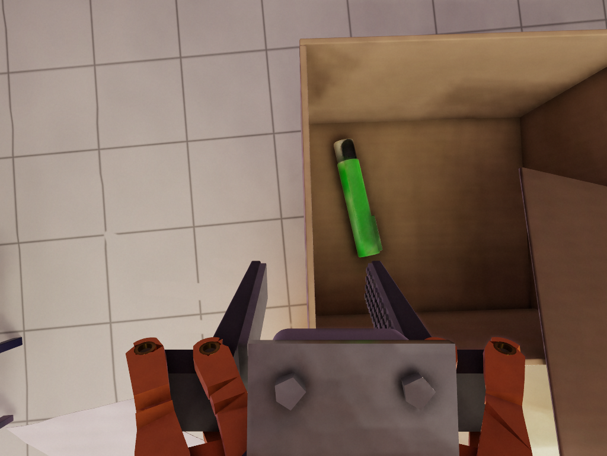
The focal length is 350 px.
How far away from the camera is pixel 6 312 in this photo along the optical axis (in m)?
1.33

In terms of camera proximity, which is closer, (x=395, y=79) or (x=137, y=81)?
(x=395, y=79)

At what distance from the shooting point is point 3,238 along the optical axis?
1342 millimetres

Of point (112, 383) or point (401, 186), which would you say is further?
point (112, 383)

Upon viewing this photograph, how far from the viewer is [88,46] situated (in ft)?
4.52

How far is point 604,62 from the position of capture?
9.38 inches

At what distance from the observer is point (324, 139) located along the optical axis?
1.114ft

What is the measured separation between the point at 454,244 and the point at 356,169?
0.12 meters

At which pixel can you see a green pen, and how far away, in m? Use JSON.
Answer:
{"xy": [366, 237], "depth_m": 0.317}

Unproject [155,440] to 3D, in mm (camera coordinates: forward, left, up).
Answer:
(75, 32, -46)

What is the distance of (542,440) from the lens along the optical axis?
0.33m

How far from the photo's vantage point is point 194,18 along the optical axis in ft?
4.54

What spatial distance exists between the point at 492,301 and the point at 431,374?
1.104 feet

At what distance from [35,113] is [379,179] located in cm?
158.0

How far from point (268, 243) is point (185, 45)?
0.85 metres

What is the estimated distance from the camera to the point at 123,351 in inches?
52.13

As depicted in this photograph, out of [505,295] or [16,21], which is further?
[16,21]

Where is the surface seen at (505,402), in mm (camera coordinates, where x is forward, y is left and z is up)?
(85, -50, -43)
